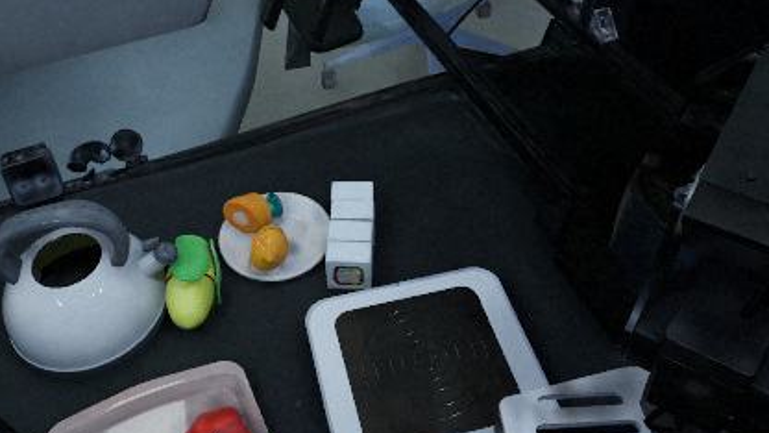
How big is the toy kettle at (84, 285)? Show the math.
True span ~ 12.0 cm
Edge pixels: (2, 304), (162, 269)
Span in the image = sqrt((162 - 2)**2 + (304 - 269)**2) = 164 px
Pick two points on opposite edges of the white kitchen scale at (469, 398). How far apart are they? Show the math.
True span ~ 15.3 cm
Edge pixels: (331, 431), (546, 381)
Span in the image = sqrt((546 - 331)**2 + (431 - 381)**2) = 221 px
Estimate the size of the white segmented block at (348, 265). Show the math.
True span ~ 4.2 cm
Edge pixels: (348, 240), (348, 288)
Span in the image = 288 - 240 = 48 px
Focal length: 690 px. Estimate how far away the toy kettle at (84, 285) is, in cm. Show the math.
Distance from the camera = focal length * true span / span in the image = 690 * 12.0 / 164 = 50.5 cm
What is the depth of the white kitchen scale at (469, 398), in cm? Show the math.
Distance from the camera = focal length * true span / span in the image = 690 * 15.3 / 221 = 47.8 cm
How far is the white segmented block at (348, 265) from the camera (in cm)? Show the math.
Distance from the camera = focal length * true span / span in the image = 690 * 4.2 / 48 = 60.4 cm
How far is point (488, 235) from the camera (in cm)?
61.2
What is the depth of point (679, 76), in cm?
71.2
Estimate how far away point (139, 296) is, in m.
0.529
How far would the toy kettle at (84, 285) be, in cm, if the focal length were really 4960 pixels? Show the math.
Distance from the camera = focal length * true span / span in the image = 4960 * 12.0 / 164 = 362.9 cm
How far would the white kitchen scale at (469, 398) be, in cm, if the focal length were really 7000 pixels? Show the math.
Distance from the camera = focal length * true span / span in the image = 7000 * 15.3 / 221 = 484.6 cm
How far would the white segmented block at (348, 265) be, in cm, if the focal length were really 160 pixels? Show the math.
Distance from the camera = focal length * true span / span in the image = 160 * 4.2 / 48 = 14.0 cm
